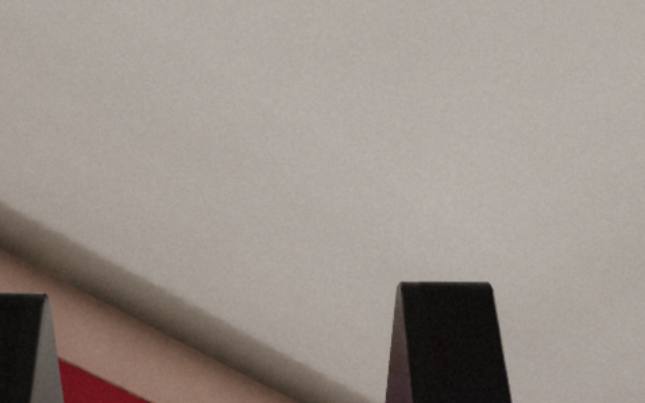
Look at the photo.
Checking the spot at <250, 251> against the spot at <104, 53>, the one with less depth is the spot at <104, 53>.
The depth of the spot at <185, 12> is nineteen centimetres.
Going straight from the spot at <30, 73> to the spot at <16, 173> covers two centimetres.
The distance between the camera and the spot at <30, 73> comes out to nineteen centimetres.
The picture puts the spot at <16, 173> at a depth of twenty centimetres.
The spot at <18, 81> is at a depth of nineteen centimetres.
As far as I can tell, the spot at <262, 121> is twenty centimetres from the camera.
